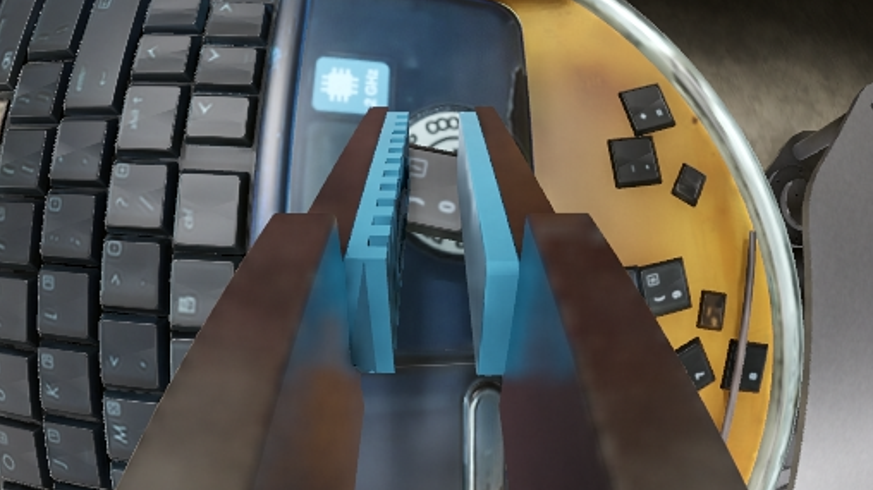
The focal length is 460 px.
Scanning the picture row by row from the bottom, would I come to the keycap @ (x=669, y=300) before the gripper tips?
yes
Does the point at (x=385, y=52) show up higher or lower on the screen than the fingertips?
higher
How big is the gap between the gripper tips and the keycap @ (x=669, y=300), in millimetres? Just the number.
102
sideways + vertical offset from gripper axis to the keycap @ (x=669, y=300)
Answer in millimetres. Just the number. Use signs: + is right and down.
[79, 60]
